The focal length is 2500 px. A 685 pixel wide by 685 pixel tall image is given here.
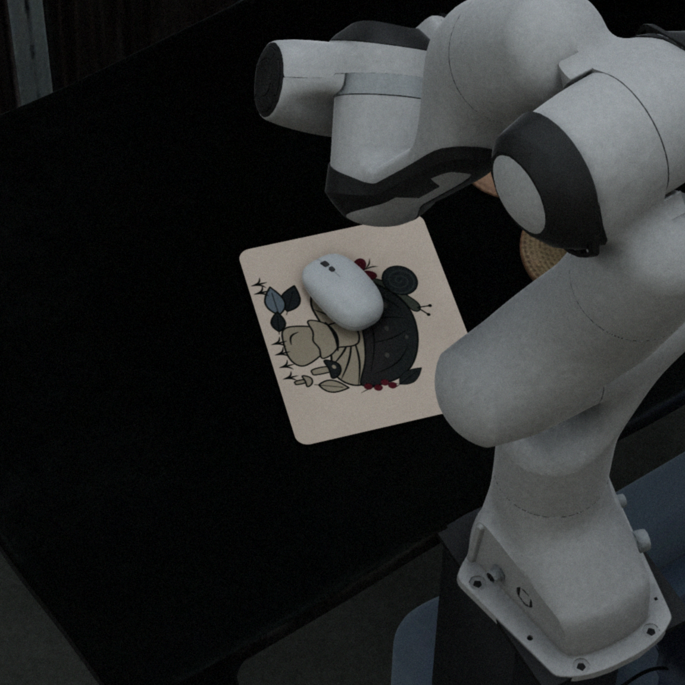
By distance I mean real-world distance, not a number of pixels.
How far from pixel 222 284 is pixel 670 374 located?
1.592 ft

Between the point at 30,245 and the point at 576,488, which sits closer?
the point at 576,488

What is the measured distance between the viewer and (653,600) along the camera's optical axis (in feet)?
8.01

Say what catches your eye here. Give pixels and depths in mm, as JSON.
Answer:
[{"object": "computer mouse", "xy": [339, 283], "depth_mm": 2638}]

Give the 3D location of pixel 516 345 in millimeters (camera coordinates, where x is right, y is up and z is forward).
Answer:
(148, -3, 2123)

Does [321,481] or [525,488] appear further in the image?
[321,481]

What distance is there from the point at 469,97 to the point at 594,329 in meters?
0.21

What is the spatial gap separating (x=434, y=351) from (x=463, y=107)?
0.62 meters

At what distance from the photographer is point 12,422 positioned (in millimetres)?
2568

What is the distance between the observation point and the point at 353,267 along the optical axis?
2.66m

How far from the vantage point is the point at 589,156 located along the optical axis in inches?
73.65

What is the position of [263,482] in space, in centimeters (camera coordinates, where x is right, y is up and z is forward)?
(-8.0, -14.2, 252.8)

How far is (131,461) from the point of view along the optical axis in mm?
2541

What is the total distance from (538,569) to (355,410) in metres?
0.31

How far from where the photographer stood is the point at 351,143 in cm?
224.1

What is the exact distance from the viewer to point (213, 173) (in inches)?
109.05

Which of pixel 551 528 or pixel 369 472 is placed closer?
pixel 551 528

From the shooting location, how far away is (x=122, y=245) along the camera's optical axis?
2.71 metres
